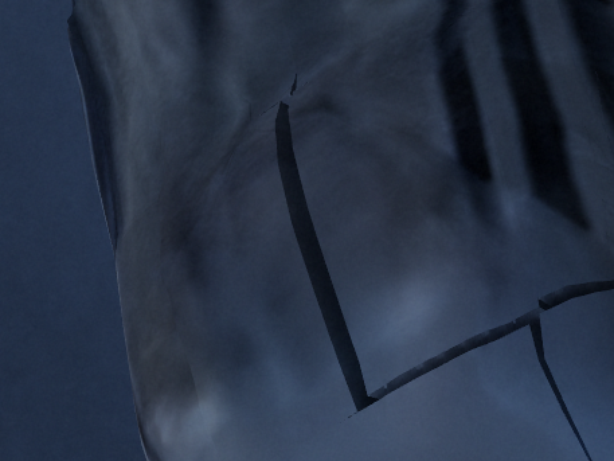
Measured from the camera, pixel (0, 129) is 77 cm away.
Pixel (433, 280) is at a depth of 49 cm.
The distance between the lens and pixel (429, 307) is 49 cm.
